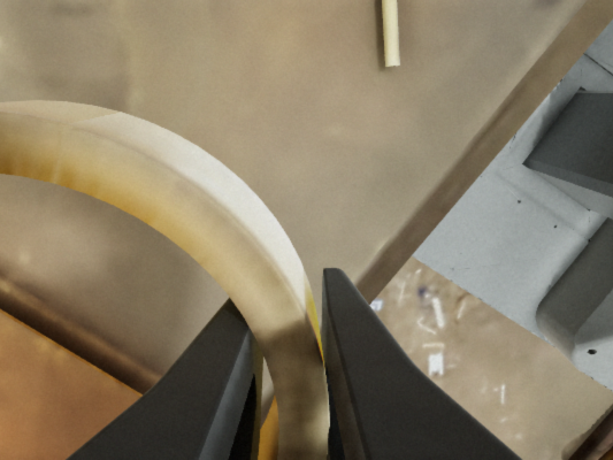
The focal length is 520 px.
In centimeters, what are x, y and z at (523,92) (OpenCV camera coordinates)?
(6.6, -4.1, 15.9)

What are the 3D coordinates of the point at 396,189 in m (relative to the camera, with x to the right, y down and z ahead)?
(0.027, -0.012, 0.160)

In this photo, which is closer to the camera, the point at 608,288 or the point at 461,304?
the point at 608,288

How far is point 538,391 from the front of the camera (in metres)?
1.106

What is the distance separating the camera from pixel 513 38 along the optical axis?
5.87 inches

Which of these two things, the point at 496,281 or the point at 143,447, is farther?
the point at 496,281

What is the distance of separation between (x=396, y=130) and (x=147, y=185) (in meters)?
0.106

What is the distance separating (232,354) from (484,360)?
1.121m

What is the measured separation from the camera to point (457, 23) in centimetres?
14.8

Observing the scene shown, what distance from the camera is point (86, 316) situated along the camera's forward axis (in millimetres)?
169

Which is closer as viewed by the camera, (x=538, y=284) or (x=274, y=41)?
(x=274, y=41)

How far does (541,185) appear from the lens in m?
0.726

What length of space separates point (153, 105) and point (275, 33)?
0.041 m

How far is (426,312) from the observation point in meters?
1.054

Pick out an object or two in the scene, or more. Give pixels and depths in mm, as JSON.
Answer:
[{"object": "thin pale yellow rod", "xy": [389, 16], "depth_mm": 142}, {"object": "yellow tape roll", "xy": [181, 179], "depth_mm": 63}]

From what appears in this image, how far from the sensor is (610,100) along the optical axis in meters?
0.610

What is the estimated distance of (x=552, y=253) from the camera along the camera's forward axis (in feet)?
2.458

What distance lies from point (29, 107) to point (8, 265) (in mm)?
116
